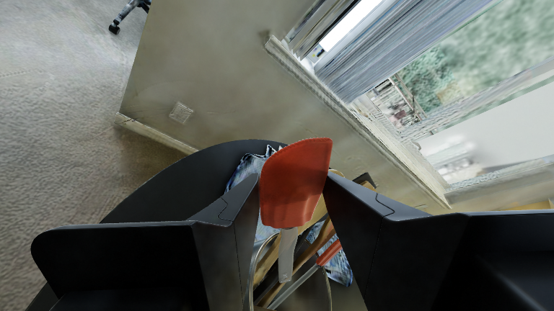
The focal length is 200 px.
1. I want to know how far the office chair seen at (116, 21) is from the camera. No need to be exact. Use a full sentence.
From the viewpoint of this photo, the office chair seen at (116, 21) is 123 cm away.
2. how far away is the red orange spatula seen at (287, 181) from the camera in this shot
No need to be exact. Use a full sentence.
The red orange spatula seen at (287, 181) appears at a camera distance of 9 cm.
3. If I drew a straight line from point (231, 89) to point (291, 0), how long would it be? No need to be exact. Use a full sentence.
Measured in 3D, the distance from point (231, 89) to point (291, 0) is 40 cm.
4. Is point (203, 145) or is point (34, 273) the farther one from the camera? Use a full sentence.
Of the two, point (203, 145) and point (34, 273), the farther is point (203, 145).
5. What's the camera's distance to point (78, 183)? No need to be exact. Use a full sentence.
The camera sees point (78, 183) at a depth of 85 cm.
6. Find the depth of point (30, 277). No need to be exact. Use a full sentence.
The depth of point (30, 277) is 66 cm.
